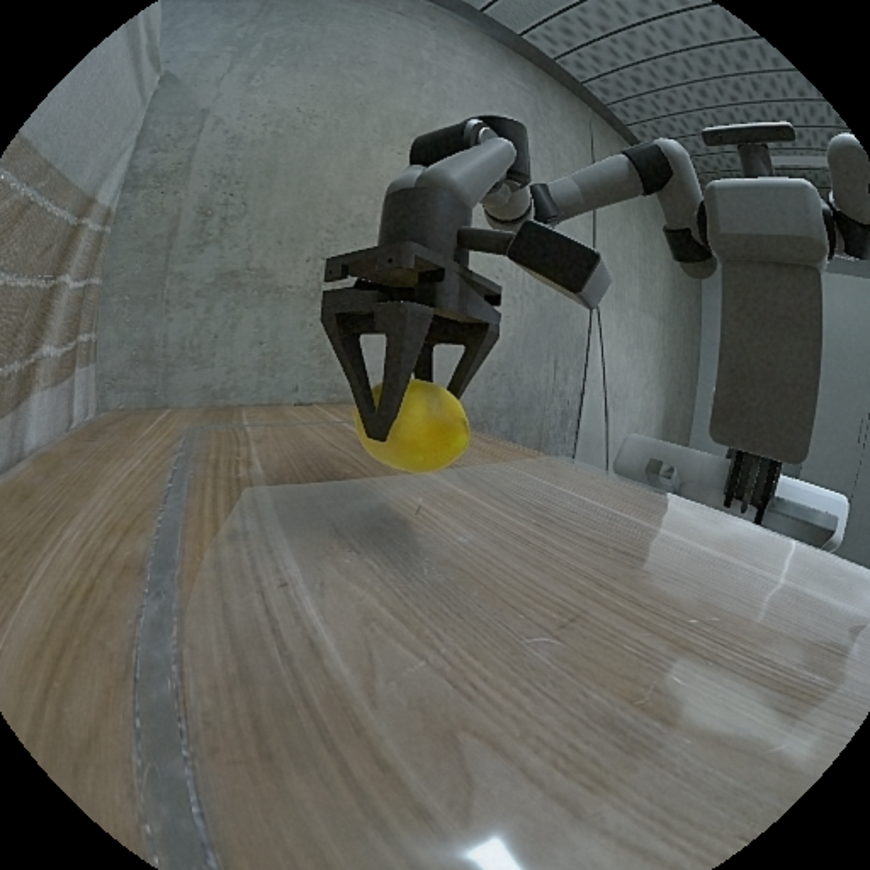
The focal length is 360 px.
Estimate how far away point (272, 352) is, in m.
0.733
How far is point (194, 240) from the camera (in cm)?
57.2
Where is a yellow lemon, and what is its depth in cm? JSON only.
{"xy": [425, 408], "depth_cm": 18.9}
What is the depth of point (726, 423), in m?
0.389
